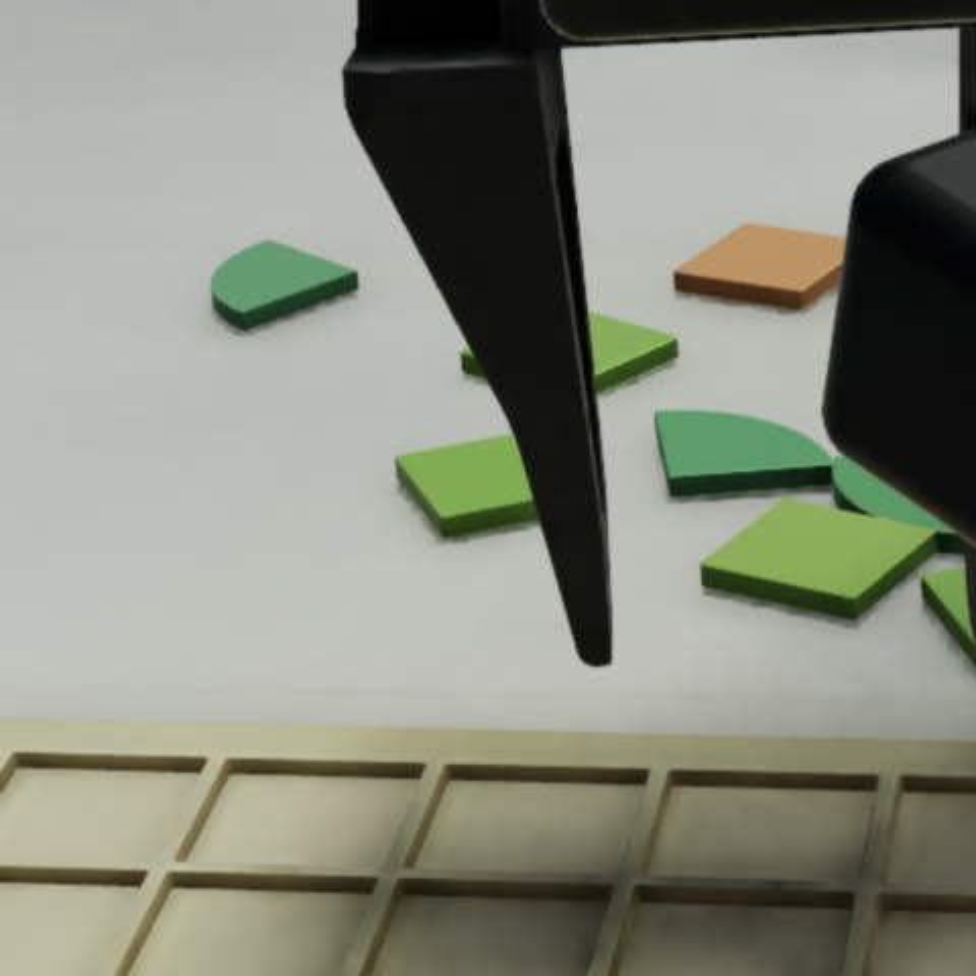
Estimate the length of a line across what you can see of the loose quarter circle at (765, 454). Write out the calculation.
Actual size ~ 2.6 cm
Edges: (661, 454), (829, 454)
Size in pixels = 829 - 661 = 168 px
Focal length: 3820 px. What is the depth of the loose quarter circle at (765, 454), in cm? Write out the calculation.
Distance = focal length * actual size / size in pixels = 3820 * 2.6 / 168 = 59.1 cm
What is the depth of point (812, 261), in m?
0.662
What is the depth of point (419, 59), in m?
0.397
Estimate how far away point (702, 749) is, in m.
0.493
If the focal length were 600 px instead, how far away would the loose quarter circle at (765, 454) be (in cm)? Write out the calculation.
Distance = focal length * actual size / size in pixels = 600 * 2.6 / 168 = 9.3 cm
